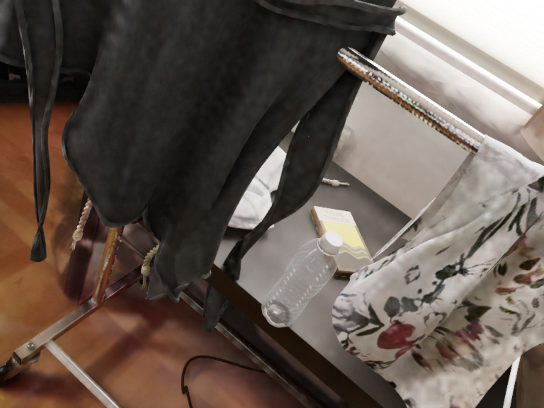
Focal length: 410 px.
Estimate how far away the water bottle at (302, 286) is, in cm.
60.4
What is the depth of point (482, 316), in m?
0.46
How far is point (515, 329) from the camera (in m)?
0.42
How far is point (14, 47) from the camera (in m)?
0.41
